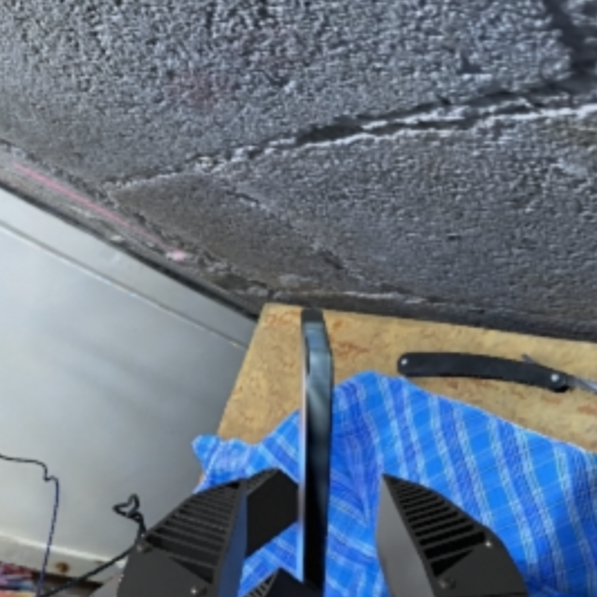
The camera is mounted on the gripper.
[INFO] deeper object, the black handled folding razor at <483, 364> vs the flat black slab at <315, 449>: The black handled folding razor.
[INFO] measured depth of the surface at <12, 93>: 13 in.
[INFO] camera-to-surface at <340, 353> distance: 20 in.
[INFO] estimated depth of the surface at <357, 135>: 10 in.
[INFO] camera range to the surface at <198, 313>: 30 in.
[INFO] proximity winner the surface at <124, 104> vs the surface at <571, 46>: The surface at <571, 46>.
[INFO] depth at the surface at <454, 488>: 15 in.
